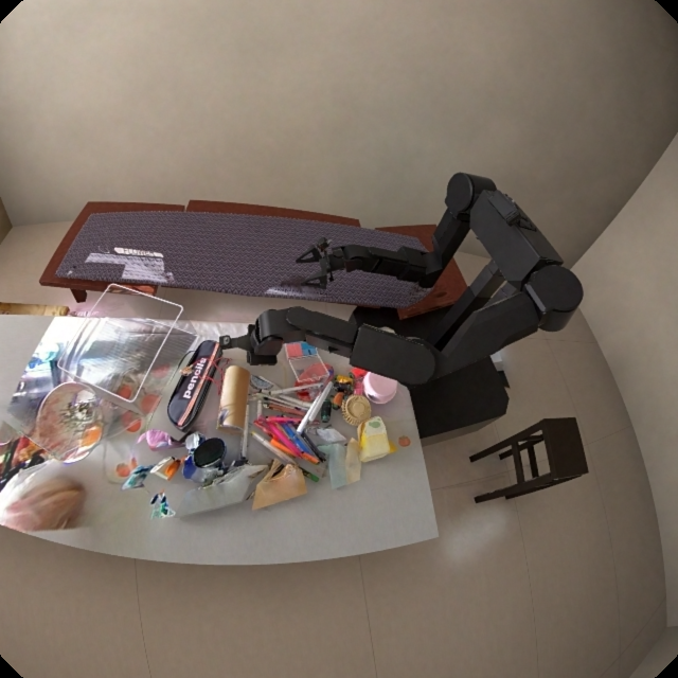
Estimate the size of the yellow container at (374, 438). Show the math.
True span ≈ 10.0 cm
Edges: (367, 419), (376, 458)
Span in pixels = √((376 - 367)² + (458 - 419)²) = 40 px
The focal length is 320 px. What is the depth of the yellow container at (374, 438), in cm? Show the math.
Depth = focal length · true span / span in pixels = 320 · 10.0 / 40 = 80.0 cm
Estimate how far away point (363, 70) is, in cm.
111.7
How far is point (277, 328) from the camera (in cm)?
65.3
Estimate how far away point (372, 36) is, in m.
0.97
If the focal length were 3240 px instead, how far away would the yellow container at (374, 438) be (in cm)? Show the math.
Depth = focal length · true span / span in pixels = 3240 · 10.0 / 40 = 810.0 cm
